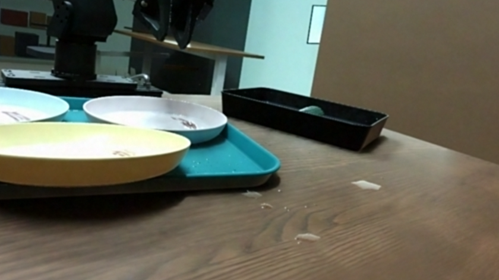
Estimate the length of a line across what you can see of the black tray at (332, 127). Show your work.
Real size ≈ 27.3 cm
Edge pixels: (221, 99), (379, 134)
Size in pixels = √((379 − 221)² + (134 − 99)²) = 162 px
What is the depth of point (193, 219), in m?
0.292
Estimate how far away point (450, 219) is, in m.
0.372
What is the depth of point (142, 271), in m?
0.222
